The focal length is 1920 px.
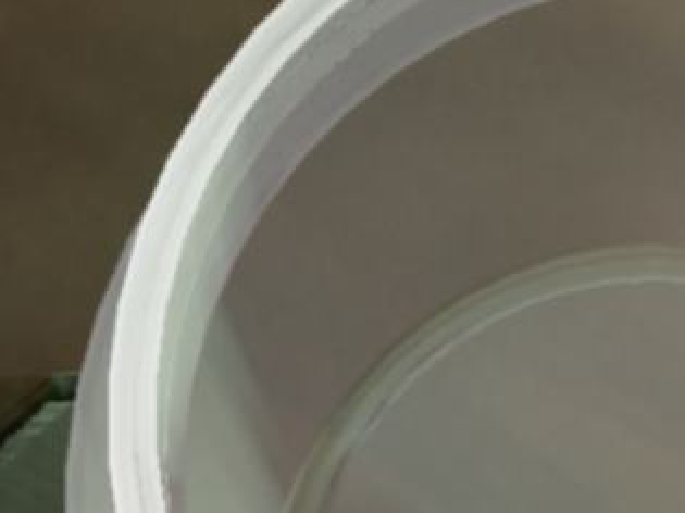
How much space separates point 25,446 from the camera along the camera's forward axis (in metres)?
0.094

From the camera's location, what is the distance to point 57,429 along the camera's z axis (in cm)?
10.1

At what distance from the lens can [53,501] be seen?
0.325ft

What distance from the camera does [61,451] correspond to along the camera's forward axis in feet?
0.333

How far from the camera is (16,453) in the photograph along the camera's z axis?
93 millimetres
